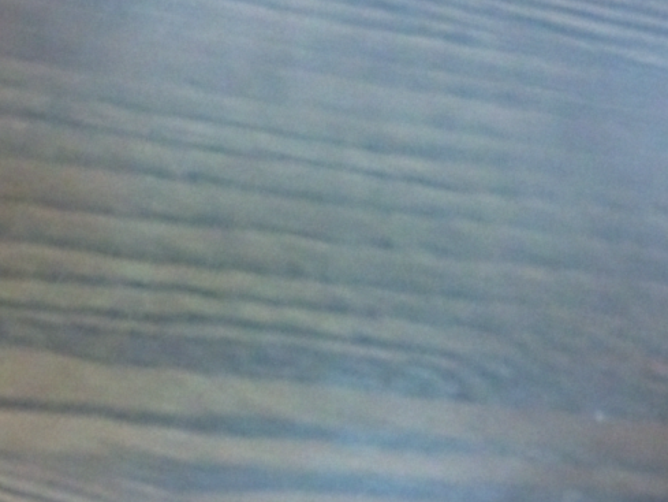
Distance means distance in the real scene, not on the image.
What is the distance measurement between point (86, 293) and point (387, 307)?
0.209 feet

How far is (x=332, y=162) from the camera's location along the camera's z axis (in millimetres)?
225

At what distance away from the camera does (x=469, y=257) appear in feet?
0.719

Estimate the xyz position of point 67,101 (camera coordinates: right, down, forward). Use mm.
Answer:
(-60, -33, 227)

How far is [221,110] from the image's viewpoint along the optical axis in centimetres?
22.8

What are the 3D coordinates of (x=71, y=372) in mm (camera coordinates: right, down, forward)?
(-54, 25, 207)

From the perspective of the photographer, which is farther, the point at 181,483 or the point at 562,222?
the point at 562,222

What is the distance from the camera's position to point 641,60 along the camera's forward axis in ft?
0.777

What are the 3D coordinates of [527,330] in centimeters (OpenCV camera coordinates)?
(4.1, 1.7, 21.5)

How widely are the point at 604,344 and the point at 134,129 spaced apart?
0.368 ft

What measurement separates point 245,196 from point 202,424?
51 mm

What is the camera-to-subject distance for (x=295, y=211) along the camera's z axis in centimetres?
22.1

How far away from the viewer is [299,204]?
221 mm

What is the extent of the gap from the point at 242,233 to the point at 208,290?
0.58 inches

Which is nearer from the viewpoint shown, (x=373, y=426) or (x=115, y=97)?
(x=373, y=426)

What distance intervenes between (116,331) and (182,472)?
1.29 inches

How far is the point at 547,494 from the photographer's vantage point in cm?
20.3

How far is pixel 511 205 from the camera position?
0.734 feet

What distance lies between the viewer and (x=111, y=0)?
23.6 centimetres
